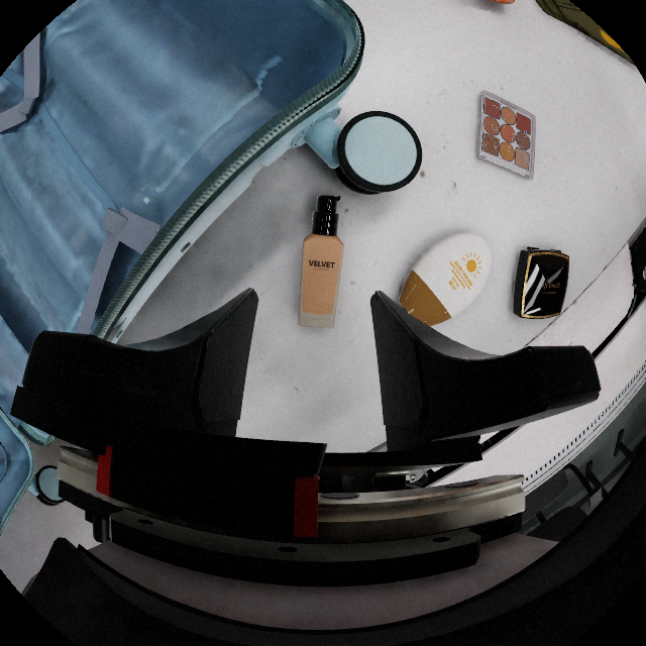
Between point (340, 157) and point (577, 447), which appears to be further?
point (577, 447)

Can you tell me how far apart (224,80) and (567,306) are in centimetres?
40.7

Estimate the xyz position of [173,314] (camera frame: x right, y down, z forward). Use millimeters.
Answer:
(-138, -8, 233)

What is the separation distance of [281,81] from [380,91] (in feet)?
0.263

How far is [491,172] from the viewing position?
0.621ft

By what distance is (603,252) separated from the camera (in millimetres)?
211

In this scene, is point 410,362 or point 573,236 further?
point 573,236

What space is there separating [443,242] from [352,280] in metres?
0.080

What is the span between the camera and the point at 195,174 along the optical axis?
17.2 centimetres

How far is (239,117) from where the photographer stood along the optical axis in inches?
6.56

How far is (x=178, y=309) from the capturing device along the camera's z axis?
9.10 inches

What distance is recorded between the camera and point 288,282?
0.225 m

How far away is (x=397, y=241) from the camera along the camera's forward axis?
0.214 m

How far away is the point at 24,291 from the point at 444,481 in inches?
23.84

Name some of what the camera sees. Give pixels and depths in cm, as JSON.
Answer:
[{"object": "black square compact", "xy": [536, 294], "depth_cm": 21.1}, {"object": "foundation bottle", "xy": [329, 257], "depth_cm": 19.0}, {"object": "white oval bottle", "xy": [464, 257], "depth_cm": 19.6}]

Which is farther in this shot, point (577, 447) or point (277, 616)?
point (577, 447)

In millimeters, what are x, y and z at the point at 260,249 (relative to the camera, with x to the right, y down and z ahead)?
(-50, -58, 215)

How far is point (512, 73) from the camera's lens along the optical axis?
147mm
